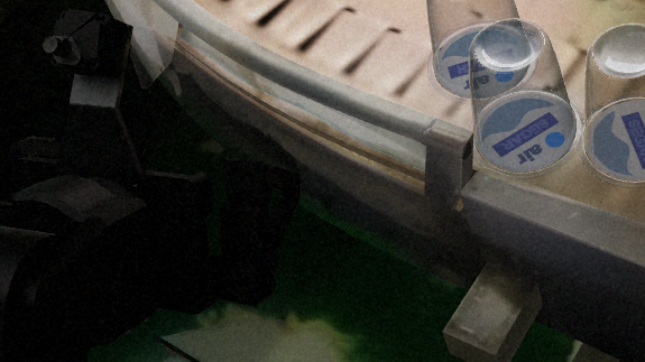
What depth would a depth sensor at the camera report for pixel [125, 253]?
61.4 cm.
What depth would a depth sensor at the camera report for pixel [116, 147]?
64.6 cm.
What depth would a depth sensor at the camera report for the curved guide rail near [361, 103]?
88.5 cm.
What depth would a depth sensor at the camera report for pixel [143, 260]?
62.7 cm.
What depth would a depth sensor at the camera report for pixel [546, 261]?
86.7 cm.
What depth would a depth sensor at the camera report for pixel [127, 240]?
61.5 cm.
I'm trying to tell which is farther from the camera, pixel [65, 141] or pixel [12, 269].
Pixel [65, 141].
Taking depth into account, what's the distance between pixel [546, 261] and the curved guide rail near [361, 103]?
15.0 cm.
